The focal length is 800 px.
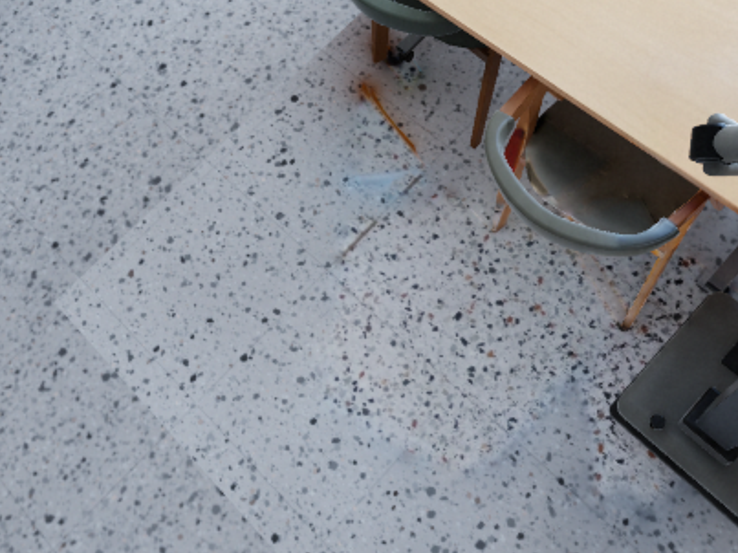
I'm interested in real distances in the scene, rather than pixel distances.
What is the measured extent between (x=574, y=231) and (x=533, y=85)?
1.423ft

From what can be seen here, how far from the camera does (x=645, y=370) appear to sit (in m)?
2.231

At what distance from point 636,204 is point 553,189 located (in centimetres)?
22.5

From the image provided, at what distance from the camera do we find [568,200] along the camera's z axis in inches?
85.38

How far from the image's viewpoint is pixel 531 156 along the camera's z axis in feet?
7.312

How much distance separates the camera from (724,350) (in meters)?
2.190

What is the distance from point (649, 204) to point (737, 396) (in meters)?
0.631

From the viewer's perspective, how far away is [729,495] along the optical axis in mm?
2077

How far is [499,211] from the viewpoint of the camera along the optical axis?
2.516 meters

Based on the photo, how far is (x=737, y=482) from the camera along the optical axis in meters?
2.078

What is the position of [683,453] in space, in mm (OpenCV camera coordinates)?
(852, 473, 2129)

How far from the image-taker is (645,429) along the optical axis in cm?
217.9

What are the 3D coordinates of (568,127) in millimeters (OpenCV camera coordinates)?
(574, -426, 2222)

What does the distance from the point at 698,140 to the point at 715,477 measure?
106.7 cm

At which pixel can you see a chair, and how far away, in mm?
[575,154], 2197 mm
